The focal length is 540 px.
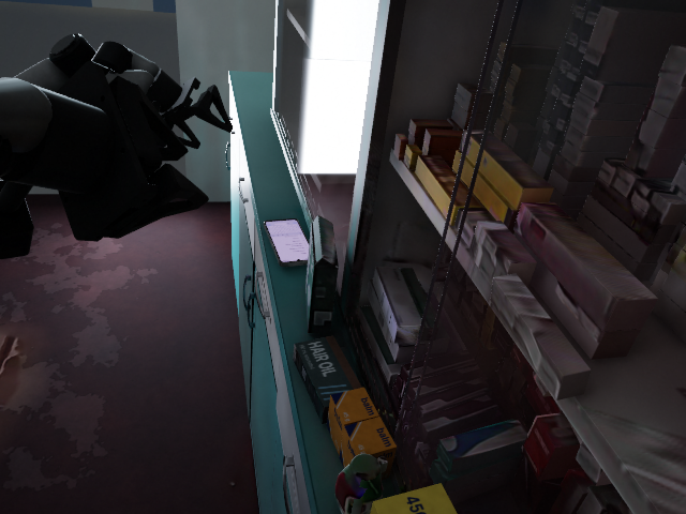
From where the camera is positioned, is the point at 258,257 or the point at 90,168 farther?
the point at 258,257

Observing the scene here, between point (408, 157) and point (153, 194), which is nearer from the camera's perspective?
point (153, 194)

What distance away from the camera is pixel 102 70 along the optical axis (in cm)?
34.9

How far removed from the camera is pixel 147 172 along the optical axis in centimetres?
35.2

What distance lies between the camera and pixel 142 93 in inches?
14.74

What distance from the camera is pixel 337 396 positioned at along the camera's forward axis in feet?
2.333

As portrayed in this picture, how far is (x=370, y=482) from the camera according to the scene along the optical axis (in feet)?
1.980

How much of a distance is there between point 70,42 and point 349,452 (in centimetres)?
74.6

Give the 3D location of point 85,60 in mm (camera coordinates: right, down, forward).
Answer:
(-410, -313, 856)

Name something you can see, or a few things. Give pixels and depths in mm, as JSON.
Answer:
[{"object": "white box", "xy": [399, 298], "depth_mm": 786}, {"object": "green printed box", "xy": [325, 263], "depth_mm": 835}, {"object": "smartphone", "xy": [297, 248], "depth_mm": 1090}, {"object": "small yellow orange box", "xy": [342, 407], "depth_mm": 697}]

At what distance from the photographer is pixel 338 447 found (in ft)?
2.329

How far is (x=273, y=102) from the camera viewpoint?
1698 millimetres

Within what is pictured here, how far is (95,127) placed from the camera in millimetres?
321

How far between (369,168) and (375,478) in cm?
40.3

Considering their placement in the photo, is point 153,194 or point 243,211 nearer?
point 153,194

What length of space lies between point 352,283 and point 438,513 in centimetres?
44.1

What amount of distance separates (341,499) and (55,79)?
0.766 metres

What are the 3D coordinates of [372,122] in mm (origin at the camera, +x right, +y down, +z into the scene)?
(39, -180, 721)
